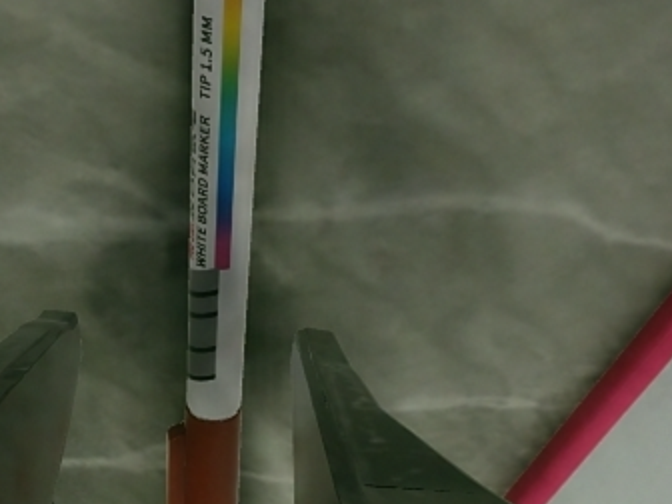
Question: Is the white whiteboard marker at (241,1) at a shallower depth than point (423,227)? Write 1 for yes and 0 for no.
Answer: 1

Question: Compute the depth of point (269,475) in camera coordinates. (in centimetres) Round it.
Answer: 19 centimetres

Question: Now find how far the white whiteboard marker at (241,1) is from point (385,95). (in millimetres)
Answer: 30 millimetres

